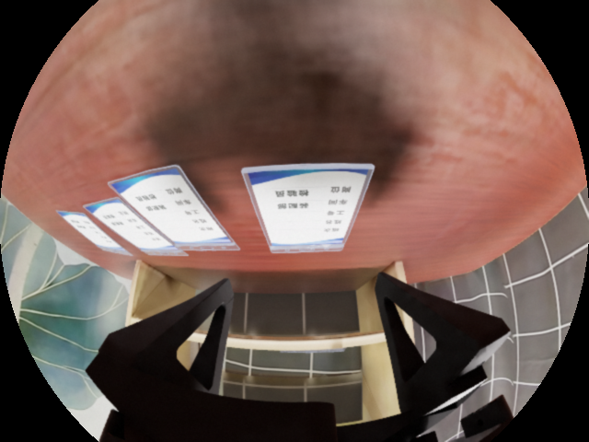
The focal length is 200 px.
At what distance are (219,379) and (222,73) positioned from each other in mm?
138

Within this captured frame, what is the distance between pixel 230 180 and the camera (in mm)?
111

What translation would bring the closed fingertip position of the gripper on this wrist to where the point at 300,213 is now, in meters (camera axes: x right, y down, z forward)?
(-0.002, -0.042, 0.027)

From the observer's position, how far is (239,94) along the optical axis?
67 millimetres

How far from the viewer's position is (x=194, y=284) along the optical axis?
36.4 centimetres

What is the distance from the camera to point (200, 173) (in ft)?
0.342

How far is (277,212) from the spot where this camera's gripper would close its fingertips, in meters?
0.053

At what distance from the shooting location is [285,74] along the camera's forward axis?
6.0 centimetres

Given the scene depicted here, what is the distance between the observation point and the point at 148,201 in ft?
0.394

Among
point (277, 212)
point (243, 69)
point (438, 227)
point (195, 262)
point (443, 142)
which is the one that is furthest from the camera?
point (195, 262)

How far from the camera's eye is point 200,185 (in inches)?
4.46

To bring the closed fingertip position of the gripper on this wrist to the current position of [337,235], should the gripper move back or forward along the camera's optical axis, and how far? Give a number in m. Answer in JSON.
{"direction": "forward", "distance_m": 0.057}

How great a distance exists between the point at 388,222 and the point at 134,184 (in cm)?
19.2

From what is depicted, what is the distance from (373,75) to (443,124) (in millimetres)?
46

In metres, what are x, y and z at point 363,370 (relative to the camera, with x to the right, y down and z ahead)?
(0.138, 0.302, 0.317)

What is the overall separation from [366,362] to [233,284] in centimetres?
29.4

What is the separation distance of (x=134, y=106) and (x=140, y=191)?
0.222ft

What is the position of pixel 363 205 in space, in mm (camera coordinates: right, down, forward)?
(48, -10, 135)

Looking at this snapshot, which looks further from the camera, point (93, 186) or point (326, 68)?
point (93, 186)

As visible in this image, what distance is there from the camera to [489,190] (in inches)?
4.40

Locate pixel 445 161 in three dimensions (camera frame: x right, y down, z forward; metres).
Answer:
(0.090, -0.035, 0.094)

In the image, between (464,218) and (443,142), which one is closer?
(443,142)

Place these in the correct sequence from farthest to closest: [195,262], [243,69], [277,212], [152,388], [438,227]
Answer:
[195,262] → [438,227] → [277,212] → [243,69] → [152,388]

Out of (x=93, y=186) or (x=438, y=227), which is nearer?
(x=93, y=186)

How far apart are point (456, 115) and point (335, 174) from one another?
7.3cm

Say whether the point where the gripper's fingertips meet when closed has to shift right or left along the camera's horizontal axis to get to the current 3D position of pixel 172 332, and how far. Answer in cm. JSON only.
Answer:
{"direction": "left", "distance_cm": 4.7}

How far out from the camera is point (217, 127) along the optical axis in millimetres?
80
